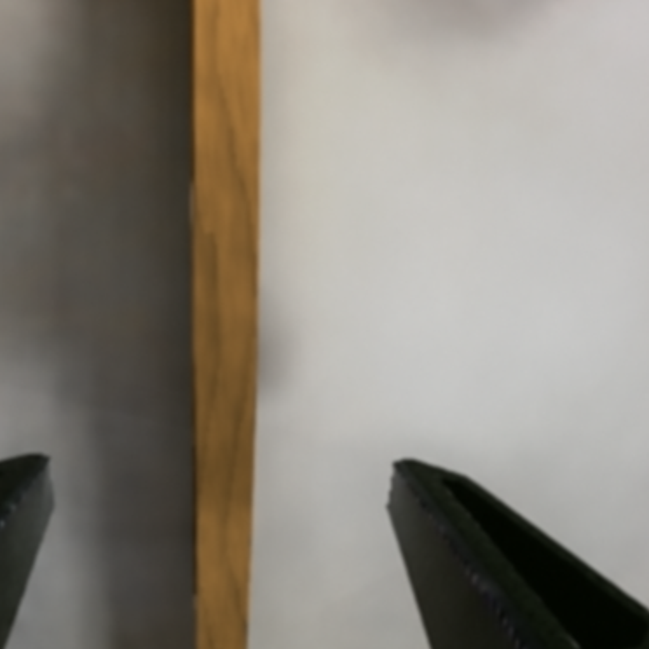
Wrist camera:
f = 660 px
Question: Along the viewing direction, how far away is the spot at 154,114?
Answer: 107 millimetres

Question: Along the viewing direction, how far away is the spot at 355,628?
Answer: 146 millimetres

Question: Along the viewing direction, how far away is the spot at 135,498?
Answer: 125 millimetres

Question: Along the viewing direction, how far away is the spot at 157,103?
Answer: 107 millimetres

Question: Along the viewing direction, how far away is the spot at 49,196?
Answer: 107 millimetres

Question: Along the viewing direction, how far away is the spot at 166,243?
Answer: 113 millimetres

